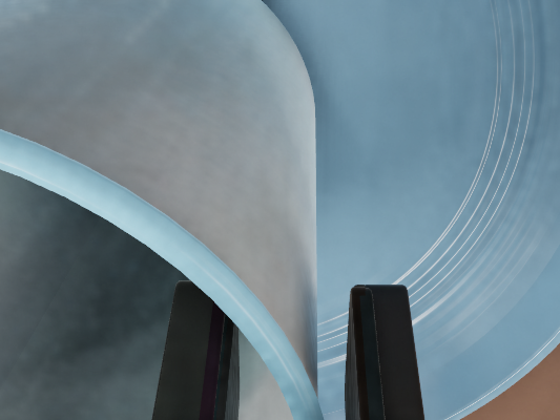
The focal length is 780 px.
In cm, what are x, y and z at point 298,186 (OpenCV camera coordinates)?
(0.3, -0.3, 11.4)

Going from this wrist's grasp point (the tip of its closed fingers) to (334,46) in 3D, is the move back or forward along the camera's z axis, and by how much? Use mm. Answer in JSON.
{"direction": "forward", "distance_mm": 50}

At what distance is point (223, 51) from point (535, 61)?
0.219 ft

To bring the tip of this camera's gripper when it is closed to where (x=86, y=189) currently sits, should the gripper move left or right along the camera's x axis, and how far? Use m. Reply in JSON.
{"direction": "left", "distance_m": 0.020}

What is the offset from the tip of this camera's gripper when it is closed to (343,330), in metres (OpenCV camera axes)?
(0.014, 0.012, 0.093)

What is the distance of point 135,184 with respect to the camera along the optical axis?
76 mm

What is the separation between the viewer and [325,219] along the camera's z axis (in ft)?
0.592

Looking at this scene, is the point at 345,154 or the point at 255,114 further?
the point at 345,154

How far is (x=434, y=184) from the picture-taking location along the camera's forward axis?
171mm

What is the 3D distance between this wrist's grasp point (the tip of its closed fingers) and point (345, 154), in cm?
7.2

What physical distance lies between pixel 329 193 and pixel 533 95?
49 mm

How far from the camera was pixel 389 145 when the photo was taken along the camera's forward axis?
0.547 ft

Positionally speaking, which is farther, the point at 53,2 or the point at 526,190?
the point at 526,190

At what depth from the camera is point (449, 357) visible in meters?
0.183

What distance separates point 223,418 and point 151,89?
0.129 ft

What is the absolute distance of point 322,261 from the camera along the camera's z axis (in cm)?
18.8

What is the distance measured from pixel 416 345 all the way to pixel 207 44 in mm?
104

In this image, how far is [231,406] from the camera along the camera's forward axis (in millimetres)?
94

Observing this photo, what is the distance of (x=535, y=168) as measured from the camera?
0.159 m

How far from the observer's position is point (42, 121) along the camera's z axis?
0.253 ft

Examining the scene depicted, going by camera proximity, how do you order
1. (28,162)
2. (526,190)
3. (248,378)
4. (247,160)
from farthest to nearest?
(526,190) > (248,378) > (247,160) > (28,162)

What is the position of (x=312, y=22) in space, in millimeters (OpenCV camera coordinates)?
(6, -37, 153)

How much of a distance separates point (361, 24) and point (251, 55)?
0.037 meters

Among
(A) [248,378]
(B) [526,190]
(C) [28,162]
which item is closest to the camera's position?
(C) [28,162]

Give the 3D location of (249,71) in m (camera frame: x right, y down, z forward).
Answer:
(-0.005, -0.021, 0.119)

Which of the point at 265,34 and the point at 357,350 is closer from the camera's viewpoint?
the point at 357,350

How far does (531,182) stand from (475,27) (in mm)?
35
